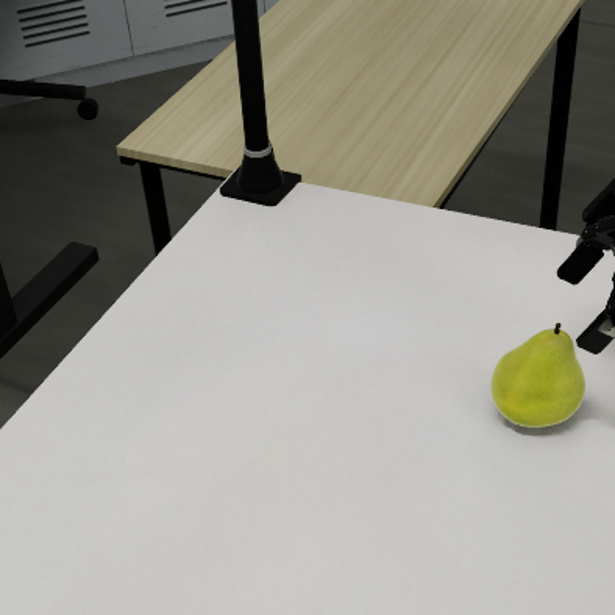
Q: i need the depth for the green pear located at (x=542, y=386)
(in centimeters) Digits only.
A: 92
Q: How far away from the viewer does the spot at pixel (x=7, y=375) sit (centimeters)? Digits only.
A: 221
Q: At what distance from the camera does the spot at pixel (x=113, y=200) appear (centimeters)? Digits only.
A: 270
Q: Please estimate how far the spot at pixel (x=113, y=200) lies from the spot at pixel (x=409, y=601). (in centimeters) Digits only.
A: 202
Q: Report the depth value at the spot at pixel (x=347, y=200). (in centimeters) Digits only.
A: 125
